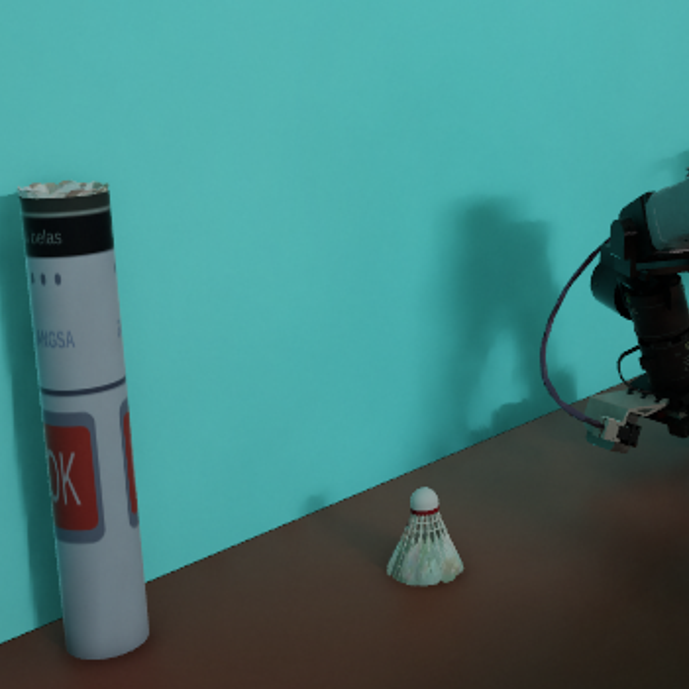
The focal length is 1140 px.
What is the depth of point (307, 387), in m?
1.06
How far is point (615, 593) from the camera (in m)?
0.90
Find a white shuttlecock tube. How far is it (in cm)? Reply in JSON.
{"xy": [79, 483], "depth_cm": 80.0}
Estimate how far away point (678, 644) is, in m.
0.82
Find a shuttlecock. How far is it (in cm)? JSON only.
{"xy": [423, 556], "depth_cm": 92.9}
